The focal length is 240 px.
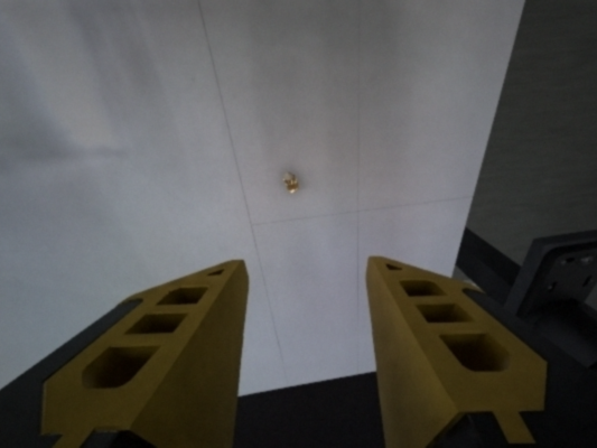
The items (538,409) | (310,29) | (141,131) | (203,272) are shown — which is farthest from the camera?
(141,131)

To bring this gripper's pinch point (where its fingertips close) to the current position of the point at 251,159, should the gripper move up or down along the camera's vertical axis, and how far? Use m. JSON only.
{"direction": "up", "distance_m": 0.064}

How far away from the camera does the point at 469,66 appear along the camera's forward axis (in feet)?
0.507

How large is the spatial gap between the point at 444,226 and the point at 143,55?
0.259m

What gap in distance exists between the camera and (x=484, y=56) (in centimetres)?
15.2

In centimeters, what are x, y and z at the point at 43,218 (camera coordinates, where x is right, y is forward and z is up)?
(-18.5, 18.9, 0.4)

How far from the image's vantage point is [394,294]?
0.062 m

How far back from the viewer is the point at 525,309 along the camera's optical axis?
0.248m

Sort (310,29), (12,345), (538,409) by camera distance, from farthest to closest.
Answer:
(12,345) > (310,29) > (538,409)

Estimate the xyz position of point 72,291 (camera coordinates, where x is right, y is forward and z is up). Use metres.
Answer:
(-0.195, 0.222, -0.059)

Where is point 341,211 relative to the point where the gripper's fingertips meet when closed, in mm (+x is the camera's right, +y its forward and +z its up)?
(34, 105, 27)

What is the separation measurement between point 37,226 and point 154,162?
10.4 centimetres

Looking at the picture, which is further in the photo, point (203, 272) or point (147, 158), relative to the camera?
point (147, 158)

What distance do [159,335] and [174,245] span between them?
0.558ft

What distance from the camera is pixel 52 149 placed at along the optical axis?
16.7 cm

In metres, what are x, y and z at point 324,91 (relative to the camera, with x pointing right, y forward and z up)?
(0.018, 0.158, 0.089)

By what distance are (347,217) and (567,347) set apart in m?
0.258

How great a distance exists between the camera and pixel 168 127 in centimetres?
16.4

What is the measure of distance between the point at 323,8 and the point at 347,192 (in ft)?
0.384

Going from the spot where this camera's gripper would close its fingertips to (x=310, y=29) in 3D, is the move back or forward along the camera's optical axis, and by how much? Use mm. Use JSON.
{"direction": "forward", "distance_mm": 47}

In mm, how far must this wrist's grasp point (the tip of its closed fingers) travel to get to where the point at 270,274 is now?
140

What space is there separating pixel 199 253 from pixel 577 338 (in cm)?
36.8

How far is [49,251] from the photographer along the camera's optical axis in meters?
0.202

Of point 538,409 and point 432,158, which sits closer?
point 538,409

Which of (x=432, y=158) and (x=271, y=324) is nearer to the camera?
(x=432, y=158)

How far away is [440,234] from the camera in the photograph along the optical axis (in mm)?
220

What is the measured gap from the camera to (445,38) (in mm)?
147
